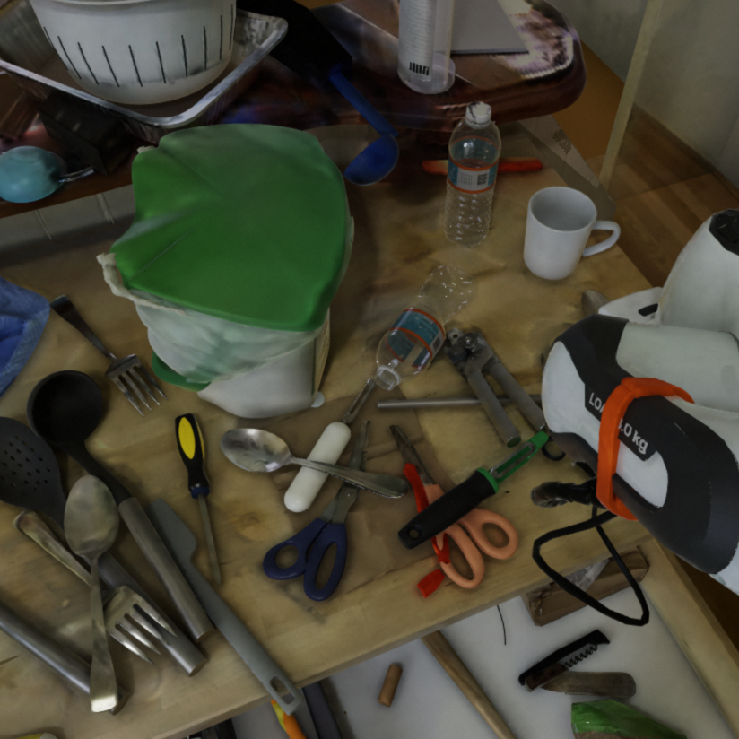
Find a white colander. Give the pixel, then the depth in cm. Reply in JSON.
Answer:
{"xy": [151, 42], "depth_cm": 84.1}

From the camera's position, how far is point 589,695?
0.87 meters

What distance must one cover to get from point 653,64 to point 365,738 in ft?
5.91

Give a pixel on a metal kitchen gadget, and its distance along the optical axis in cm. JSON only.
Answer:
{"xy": [472, 355], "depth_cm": 89.2}

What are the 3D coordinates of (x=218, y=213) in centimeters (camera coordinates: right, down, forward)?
(-14.2, -14.8, 72.6)

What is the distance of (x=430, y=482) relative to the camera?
813 mm

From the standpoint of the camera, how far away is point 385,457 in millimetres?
834

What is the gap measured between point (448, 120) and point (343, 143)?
7.79 inches

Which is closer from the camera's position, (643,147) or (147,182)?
(147,182)

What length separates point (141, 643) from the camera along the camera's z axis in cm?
73.1

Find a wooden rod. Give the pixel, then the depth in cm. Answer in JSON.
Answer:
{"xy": [453, 666], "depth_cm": 88.2}

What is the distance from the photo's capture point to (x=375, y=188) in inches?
42.97

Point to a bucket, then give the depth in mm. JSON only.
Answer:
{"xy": [236, 239], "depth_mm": 708}

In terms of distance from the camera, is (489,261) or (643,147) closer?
(489,261)

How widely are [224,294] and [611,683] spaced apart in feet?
2.03

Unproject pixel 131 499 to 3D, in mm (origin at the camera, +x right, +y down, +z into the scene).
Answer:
(-236, 128, 776)

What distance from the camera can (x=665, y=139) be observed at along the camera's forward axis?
2220 mm

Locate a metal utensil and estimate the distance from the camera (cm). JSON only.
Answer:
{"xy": [90, 512], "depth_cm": 76.2}

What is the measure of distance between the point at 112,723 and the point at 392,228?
2.182ft

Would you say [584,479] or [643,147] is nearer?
[584,479]

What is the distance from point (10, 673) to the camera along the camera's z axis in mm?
719

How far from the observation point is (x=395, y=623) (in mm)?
735
